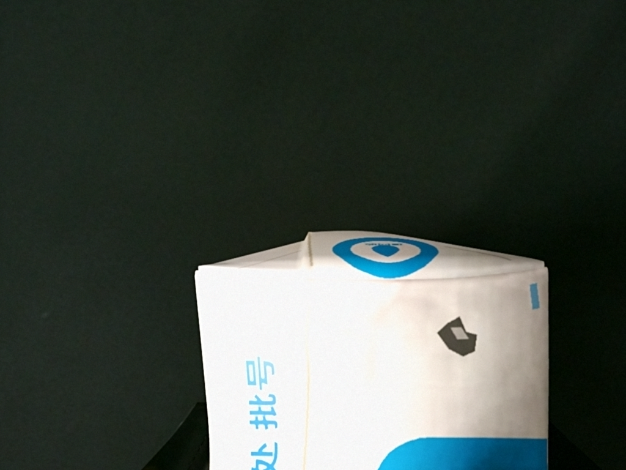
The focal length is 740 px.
### From the camera, how far is the spot at pixel (258, 52) in centimeters?
19.5 centimetres

### From the camera, how far is the spot at pixel (30, 184) in centimeters?
20.7 centimetres

### From the camera, how far is the spot at pixel (505, 174) in centimeters?
20.7 centimetres

### From the camera, how far is the spot at pixel (483, 444) in centimeters?
8.5 centimetres

### From the camera, how far is the spot at pixel (600, 240) in centimeters?
21.5 centimetres

### From the camera, how far is the spot at pixel (286, 320) in centimeters?
8.7 centimetres

